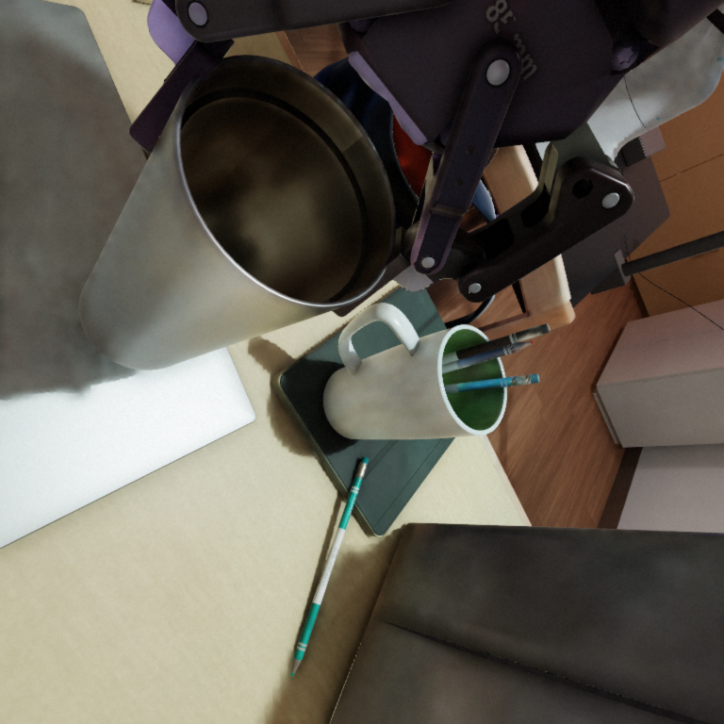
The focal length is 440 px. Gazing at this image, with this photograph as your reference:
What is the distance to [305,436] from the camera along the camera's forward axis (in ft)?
1.346

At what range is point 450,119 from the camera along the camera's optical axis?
0.392ft

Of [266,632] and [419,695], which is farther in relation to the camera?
[266,632]

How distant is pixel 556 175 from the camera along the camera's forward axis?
131 mm

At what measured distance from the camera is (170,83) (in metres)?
0.120

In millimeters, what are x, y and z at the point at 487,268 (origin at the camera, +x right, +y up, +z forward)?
(43, 32, 148)

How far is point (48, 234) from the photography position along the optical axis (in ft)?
0.951

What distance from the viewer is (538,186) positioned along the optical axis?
15.1 cm

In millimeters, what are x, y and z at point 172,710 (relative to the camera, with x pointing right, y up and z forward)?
(-131, -241, 303)

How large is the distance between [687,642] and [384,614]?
24.2cm

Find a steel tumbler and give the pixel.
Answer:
(230, 248)

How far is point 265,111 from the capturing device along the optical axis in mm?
154

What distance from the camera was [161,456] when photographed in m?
0.309

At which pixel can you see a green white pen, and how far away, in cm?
(332, 557), 39.0 cm

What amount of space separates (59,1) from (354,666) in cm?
60.5

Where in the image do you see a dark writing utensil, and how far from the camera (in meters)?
(484, 346), 0.346 meters

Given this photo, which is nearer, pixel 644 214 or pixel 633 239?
pixel 633 239

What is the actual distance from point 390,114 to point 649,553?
49.3 cm

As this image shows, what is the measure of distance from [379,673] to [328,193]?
0.382 m

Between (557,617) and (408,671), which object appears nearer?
(557,617)

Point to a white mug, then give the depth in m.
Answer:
[368, 403], 0.361 m
